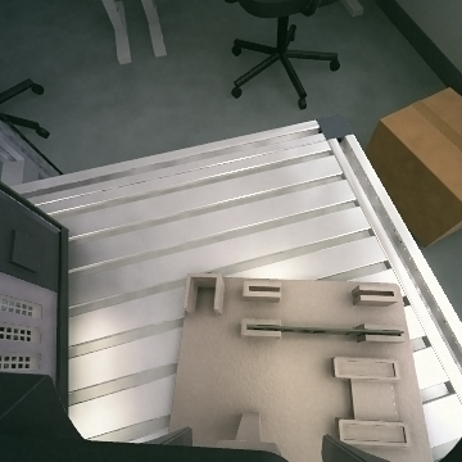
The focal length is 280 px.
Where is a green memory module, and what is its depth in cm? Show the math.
Position in the image: (303, 329)
Opposite edges: (247, 327), (398, 334)
Span in the image = sqrt((398 - 247)^2 + (334 - 327)^2) = 151 px
True span: about 13.3 cm
Distance from the camera = focal length * true span / span in the image = 280 * 13.3 / 151 = 24.7 cm
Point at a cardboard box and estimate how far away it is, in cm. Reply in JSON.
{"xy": [438, 150], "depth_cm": 99.2}
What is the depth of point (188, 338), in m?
0.272
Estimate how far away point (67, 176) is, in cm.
36.5
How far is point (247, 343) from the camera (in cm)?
26.9
